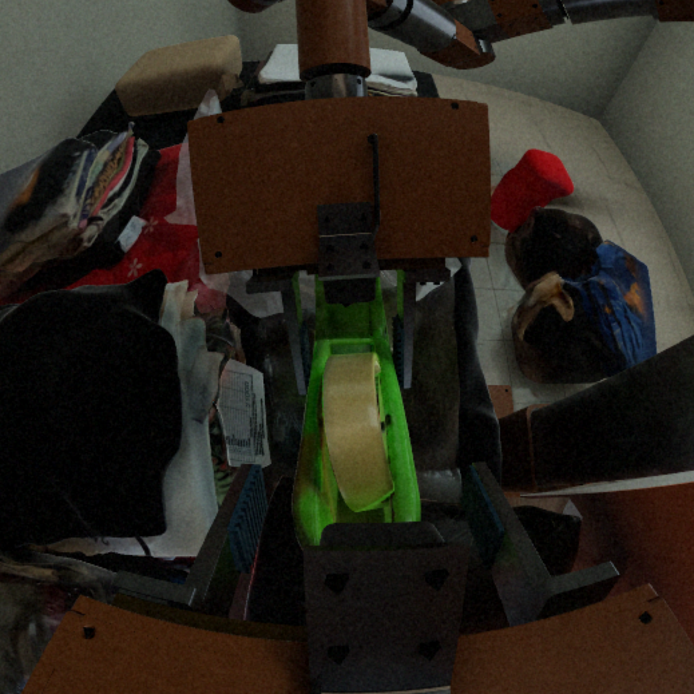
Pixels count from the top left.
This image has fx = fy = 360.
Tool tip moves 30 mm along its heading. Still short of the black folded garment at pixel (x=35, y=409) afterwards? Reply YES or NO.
YES

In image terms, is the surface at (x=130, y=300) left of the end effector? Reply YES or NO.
YES

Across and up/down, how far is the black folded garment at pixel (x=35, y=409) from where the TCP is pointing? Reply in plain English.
234 mm left and 6 mm up to line up with the black folded garment at pixel (x=35, y=409).

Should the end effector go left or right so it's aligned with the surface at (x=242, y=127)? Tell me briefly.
Looks like left.

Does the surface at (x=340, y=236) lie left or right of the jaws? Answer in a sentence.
I'd say left.

